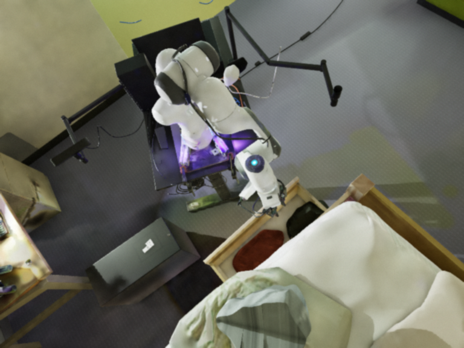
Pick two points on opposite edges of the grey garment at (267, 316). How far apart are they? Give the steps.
True size: about 23.6 cm
Endpoints: (217, 316), (309, 316)
Size in the image = 309 - 217 = 92 px
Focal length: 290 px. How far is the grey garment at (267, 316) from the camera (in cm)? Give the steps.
Depth = focal length * true size / size in the image = 290 * 23.6 / 92 = 74.4 cm
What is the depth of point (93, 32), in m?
2.188
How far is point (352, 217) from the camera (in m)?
0.912
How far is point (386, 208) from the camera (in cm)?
109.2
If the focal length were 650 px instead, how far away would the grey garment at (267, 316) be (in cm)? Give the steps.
Depth = focal length * true size / size in the image = 650 * 23.6 / 92 = 166.7 cm
